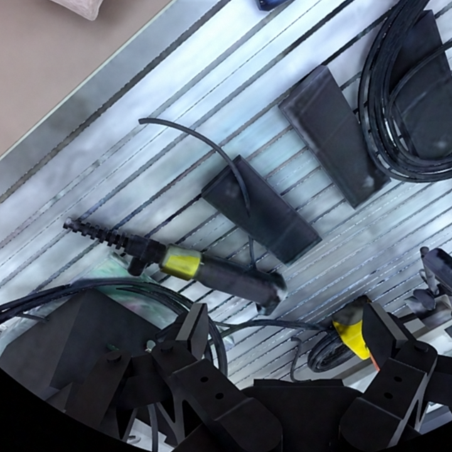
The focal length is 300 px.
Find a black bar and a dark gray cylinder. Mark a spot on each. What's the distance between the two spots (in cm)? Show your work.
Black bar: pixel (271, 209), depth: about 34.2 cm
Dark gray cylinder: pixel (247, 276), depth: about 37.3 cm
Difference in the image plane: about 8.6 cm
Depth difference = 37.3 - 34.2 = 3.1 cm
Total distance = sqrt(difference in the image plane^2 + depth difference^2) = sqrt(8.6^2 + 3.1^2) = 9.1 cm
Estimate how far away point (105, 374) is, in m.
0.104
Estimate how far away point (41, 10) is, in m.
0.119
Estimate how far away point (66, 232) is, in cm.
32.6
